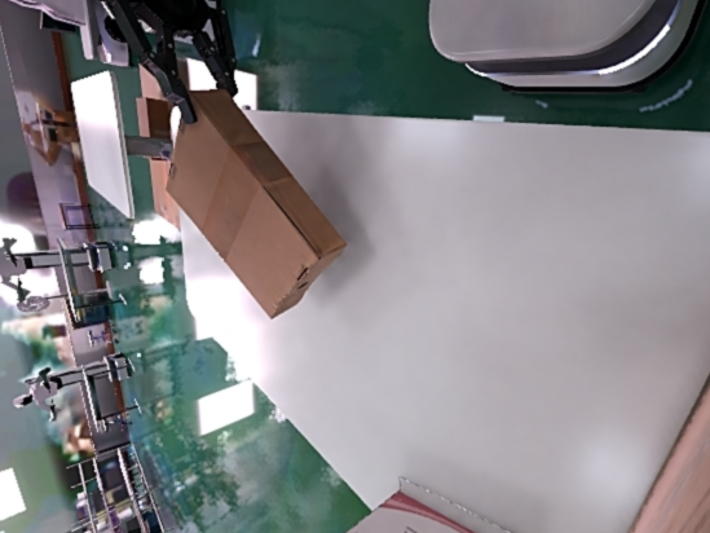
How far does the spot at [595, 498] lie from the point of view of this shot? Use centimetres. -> It's roughly 28.2 cm from the lens.
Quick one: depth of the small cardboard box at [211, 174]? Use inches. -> About 18.6 in from the camera.
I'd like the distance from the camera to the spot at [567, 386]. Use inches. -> 11.5 in.
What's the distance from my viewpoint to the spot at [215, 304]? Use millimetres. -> 1004 mm or so.
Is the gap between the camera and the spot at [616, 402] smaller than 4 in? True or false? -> false
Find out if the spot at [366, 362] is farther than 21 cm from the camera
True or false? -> true
